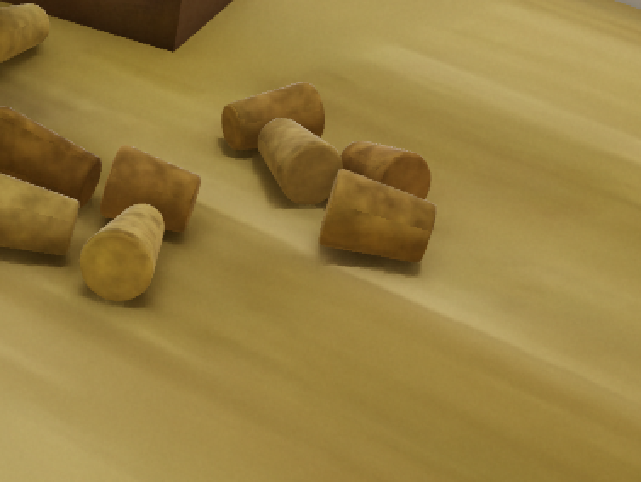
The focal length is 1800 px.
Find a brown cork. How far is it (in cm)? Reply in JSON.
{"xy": [245, 126], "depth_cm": 58.1}
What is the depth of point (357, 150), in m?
0.569
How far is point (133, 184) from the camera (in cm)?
52.7
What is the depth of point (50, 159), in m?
0.535
